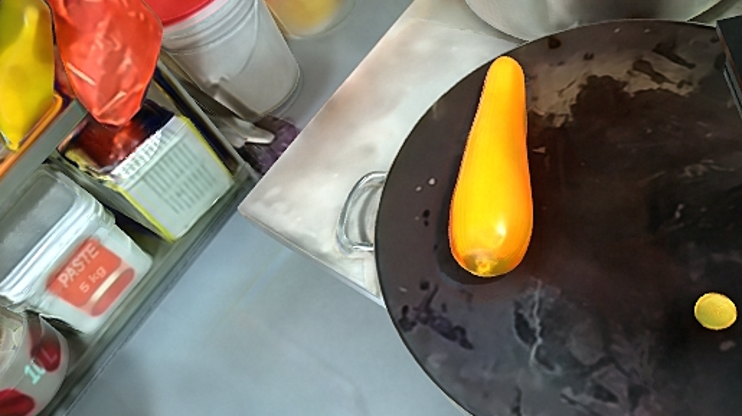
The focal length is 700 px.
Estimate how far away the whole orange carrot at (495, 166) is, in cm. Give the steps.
Physical size ≈ 4.7 cm
Endpoints: (461, 166), (528, 166)
Size in the image = 528 − 461 = 67 px
Distance from the camera = focal length × physical size / size in the image = 700 × 4.7 / 67 = 49.1 cm
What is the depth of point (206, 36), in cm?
153.8
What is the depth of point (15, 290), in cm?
127.1
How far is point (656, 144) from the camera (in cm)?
51.0
